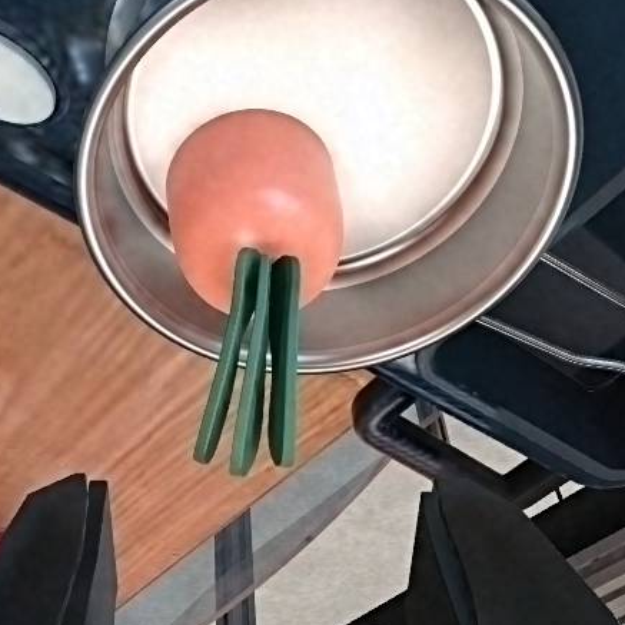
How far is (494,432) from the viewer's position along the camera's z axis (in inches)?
11.92

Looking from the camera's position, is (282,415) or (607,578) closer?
(282,415)

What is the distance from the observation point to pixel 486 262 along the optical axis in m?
0.217

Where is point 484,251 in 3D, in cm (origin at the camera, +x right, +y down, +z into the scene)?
(3.8, -1.3, 21.9)

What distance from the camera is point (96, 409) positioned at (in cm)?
34.2

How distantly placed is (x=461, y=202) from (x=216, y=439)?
0.101m

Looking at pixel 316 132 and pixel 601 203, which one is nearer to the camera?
pixel 316 132

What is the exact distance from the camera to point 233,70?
204mm

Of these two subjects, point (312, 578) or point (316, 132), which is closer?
point (316, 132)

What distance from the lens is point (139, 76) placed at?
0.202m

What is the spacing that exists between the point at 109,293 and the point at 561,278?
0.468ft

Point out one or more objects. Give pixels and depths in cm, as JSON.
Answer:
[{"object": "white stove button", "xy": [0, 89], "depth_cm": 21.0}, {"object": "carrot", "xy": [269, 180], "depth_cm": 19.0}]

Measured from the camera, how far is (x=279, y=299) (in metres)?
0.181

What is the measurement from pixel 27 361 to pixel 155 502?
9.0 cm

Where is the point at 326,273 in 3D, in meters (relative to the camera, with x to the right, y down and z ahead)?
(0.003, -0.008, 0.199)

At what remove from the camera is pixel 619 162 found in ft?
0.790

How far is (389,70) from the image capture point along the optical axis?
0.208 meters

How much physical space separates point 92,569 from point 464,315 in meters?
0.124
